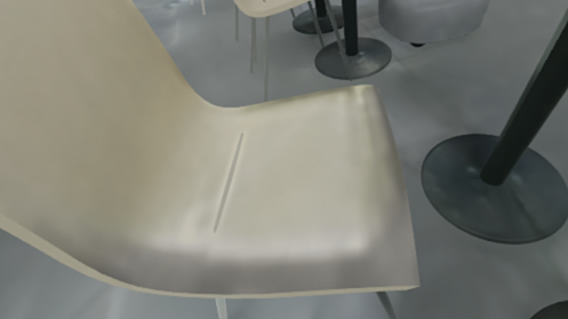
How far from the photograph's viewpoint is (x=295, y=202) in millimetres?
437

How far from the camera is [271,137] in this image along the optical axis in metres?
0.567

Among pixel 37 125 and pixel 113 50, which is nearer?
pixel 37 125

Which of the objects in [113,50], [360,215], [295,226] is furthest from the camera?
[113,50]

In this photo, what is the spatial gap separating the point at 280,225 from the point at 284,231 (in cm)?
1.3

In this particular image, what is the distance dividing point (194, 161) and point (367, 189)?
1.167ft

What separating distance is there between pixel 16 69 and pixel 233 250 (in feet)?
1.094

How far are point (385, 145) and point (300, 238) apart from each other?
22.4 centimetres

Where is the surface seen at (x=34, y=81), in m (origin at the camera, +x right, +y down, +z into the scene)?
(-0.283, -0.089, 0.359)

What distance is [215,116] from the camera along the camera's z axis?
0.654 meters

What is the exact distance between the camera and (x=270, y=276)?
372mm

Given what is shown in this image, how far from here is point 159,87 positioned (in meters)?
0.543

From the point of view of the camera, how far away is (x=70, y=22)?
40.6 cm

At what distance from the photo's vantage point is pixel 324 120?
54.2cm

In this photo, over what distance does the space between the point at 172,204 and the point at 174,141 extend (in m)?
0.131

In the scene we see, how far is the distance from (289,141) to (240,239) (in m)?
0.214

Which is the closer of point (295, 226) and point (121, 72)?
point (295, 226)

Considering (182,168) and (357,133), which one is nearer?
(357,133)

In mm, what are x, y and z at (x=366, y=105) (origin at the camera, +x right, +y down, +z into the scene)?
(178, -113, 532)

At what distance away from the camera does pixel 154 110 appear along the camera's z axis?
0.531 meters

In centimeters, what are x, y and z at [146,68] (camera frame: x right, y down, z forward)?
(-23.5, -16.1, 51.6)

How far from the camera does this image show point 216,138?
61.4 centimetres

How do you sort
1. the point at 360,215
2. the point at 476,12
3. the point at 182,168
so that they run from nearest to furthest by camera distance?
the point at 360,215 → the point at 182,168 → the point at 476,12
